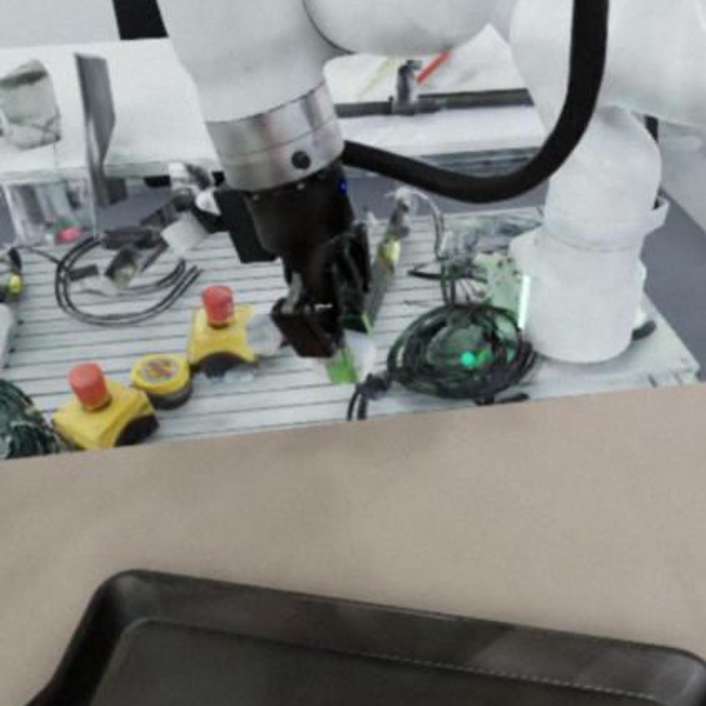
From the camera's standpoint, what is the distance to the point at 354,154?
23.27 inches

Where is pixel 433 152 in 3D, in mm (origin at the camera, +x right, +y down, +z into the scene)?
(125, -314, 1195)

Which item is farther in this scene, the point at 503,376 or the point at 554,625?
the point at 503,376

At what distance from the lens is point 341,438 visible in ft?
2.094

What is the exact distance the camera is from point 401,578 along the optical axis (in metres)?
0.530

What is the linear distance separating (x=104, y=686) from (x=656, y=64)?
0.652m

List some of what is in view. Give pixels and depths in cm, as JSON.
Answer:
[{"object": "yellow disc", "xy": [147, 374], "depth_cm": 85.5}, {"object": "emergency stop button", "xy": [221, 336], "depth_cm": 87.1}]

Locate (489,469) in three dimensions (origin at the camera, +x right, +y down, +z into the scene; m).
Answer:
(0.110, 0.094, 0.609)

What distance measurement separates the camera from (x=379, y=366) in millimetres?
921

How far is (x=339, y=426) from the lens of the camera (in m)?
0.649

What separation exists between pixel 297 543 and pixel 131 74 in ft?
3.951

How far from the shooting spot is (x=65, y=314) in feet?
3.309

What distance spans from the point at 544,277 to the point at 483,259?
12.5 cm

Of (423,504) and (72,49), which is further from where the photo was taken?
(72,49)

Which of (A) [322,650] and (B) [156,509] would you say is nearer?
(A) [322,650]

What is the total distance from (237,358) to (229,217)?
337 millimetres

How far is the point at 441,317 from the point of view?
91.8cm

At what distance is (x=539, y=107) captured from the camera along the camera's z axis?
2.552 ft
